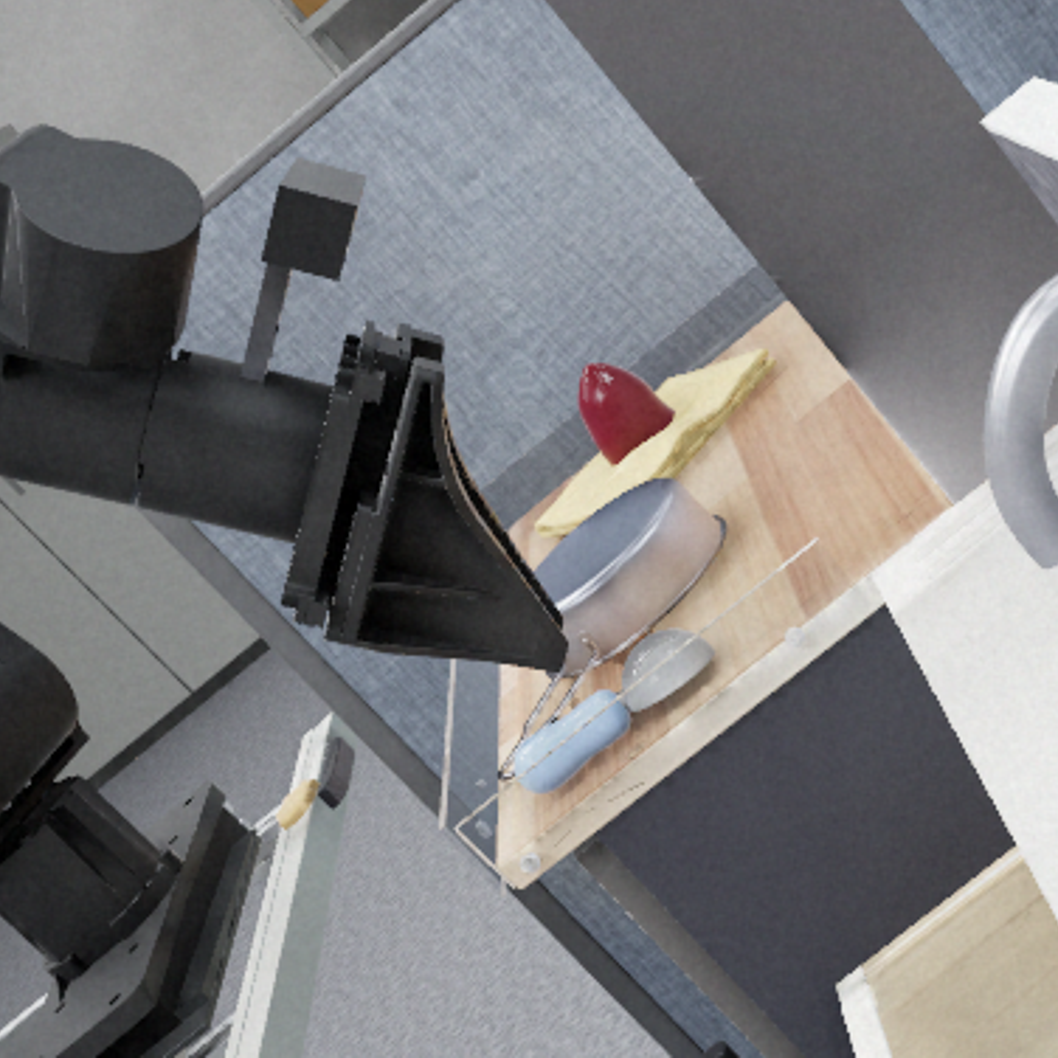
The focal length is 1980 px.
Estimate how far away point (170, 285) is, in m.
0.621
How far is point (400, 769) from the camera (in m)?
1.139
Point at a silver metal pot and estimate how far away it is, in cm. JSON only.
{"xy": [676, 541], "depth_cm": 78.8}
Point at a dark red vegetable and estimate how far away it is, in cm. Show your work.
Position in the image: (612, 409)
Endpoints: (588, 365), (643, 441)
Size in the image = √((643 - 588)² + (441 - 365)²) = 94 px
True size ≈ 4.6 cm
Distance = focal length × true size / size in the image = 1980 × 4.6 / 94 = 96.9 cm
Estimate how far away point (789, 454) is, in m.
0.840
